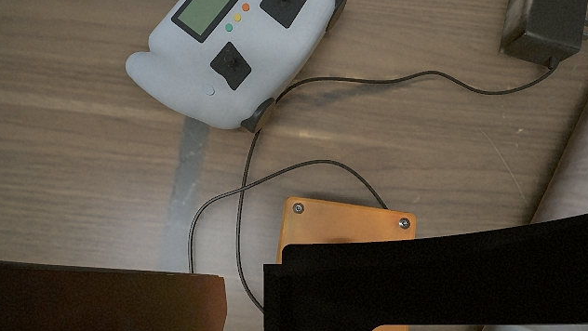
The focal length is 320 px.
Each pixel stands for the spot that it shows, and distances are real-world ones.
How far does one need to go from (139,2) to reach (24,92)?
0.108 m

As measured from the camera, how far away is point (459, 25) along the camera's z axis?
10.15 inches

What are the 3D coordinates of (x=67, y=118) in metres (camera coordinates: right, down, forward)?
(-0.166, -0.034, 0.232)

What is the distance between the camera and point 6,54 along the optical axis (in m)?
0.238

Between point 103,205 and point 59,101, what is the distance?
8.5cm

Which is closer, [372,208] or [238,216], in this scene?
[372,208]

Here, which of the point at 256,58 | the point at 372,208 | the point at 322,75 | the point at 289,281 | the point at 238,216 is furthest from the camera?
the point at 322,75

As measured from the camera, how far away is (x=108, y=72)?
23.9 centimetres

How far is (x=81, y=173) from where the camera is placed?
227mm

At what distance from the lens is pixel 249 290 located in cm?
21.8

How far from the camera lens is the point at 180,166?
0.757 feet

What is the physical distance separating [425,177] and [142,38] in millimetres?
241

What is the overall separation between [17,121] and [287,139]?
19.7 cm

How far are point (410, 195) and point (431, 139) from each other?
0.153ft

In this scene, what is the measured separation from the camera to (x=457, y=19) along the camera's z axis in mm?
259

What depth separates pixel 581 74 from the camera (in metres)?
0.256

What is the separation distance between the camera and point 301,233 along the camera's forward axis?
0.164 m

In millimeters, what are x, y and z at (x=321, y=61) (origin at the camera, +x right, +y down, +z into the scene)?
(22, -81, 248)

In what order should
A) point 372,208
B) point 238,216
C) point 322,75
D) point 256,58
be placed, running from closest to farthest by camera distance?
point 372,208, point 256,58, point 238,216, point 322,75

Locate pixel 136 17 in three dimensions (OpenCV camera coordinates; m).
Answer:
(-0.123, -0.116, 0.247)

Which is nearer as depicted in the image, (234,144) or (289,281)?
(289,281)

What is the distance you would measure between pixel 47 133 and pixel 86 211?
0.214 ft

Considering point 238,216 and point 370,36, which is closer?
point 238,216
